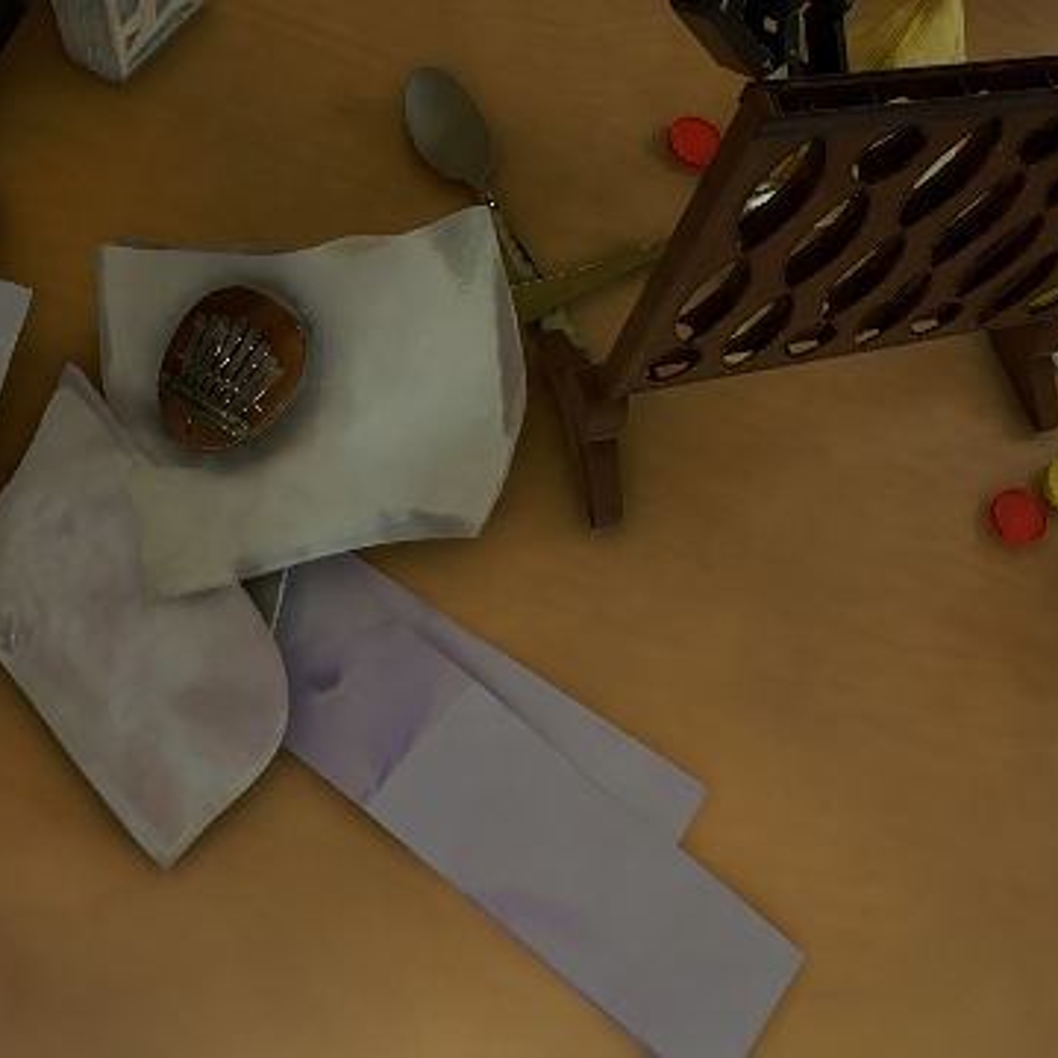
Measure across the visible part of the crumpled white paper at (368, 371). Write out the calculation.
Physical span ~ 17.3 cm
Opposite edges: (115, 423), (519, 341)
Apparent span = sqrt((519 - 115)**2 + (423 - 341)**2) = 412 px
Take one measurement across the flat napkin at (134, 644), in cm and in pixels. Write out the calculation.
Physical span ~ 15.7 cm
Opposite edges: (12, 480), (244, 790)
Apparent span = sqrt((244 - 12)**2 + (790 - 480)**2) = 387 px
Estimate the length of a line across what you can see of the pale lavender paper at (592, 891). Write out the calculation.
Physical span ~ 26.0 cm
Opposite edges: (292, 643), (761, 1030)
Apparent span = sqrt((761 - 292)**2 + (1030 - 643)**2) = 608 px
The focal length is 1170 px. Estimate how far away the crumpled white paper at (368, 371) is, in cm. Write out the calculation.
Distance from the camera = focal length * physical span / apparent span = 1170 * 17.3 / 412 = 49.1 cm
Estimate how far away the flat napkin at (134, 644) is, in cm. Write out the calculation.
Distance from the camera = focal length * physical span / apparent span = 1170 * 15.7 / 387 = 47.5 cm
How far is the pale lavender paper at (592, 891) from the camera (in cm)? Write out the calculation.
Distance from the camera = focal length * physical span / apparent span = 1170 * 26.0 / 608 = 50.0 cm
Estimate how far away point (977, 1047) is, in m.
0.53
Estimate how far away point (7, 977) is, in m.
0.44
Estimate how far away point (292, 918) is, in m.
0.47
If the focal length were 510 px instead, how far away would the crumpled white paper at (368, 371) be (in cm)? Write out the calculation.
Distance from the camera = focal length * physical span / apparent span = 510 * 17.3 / 412 = 21.4 cm
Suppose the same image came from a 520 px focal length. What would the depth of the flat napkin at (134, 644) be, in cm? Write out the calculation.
Distance from the camera = focal length * physical span / apparent span = 520 * 15.7 / 387 = 21.1 cm
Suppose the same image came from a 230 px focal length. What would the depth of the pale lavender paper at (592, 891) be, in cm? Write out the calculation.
Distance from the camera = focal length * physical span / apparent span = 230 * 26.0 / 608 = 9.8 cm
